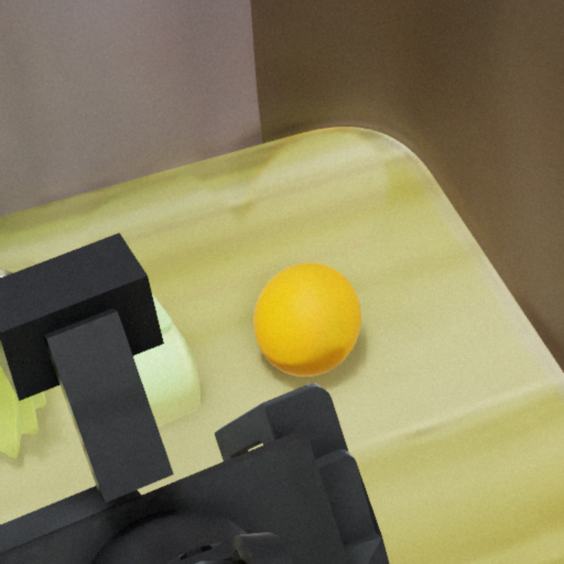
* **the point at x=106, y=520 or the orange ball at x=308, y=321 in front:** The point at x=106, y=520
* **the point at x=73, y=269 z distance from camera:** 550 mm
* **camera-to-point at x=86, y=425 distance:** 543 mm
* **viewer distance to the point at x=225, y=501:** 575 mm
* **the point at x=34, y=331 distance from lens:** 538 mm
